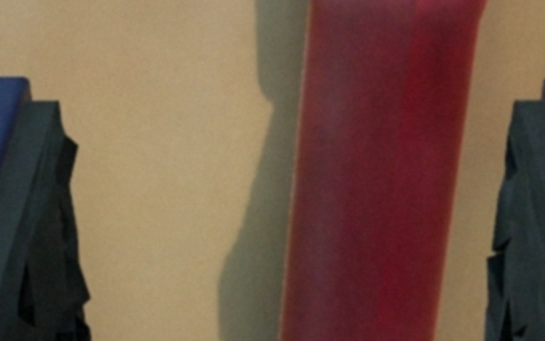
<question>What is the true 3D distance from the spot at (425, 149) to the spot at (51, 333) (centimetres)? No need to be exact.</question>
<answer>Roughly 4cm.</answer>
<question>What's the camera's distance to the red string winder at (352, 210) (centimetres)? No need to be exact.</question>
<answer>Roughly 10cm.</answer>
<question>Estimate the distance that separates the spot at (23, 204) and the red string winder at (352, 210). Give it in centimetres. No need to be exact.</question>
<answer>Roughly 4cm.</answer>
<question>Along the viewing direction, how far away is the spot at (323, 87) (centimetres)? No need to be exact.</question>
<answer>Roughly 10cm.</answer>
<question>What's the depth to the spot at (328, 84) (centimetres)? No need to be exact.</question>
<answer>Roughly 10cm.</answer>
